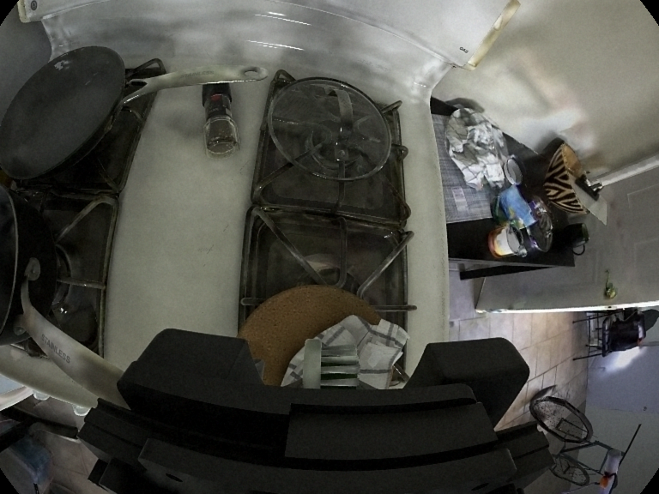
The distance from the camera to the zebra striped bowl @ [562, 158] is 698 mm.
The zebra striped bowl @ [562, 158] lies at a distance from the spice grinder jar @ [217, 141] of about 1074 mm.
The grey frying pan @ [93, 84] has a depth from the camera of 229 mm.
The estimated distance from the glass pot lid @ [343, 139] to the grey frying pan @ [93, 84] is 364 mm.
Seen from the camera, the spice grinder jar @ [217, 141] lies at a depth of 278 mm.
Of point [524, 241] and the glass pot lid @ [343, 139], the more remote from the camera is point [524, 241].
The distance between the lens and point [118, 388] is 33 mm.
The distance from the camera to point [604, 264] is 819 mm.
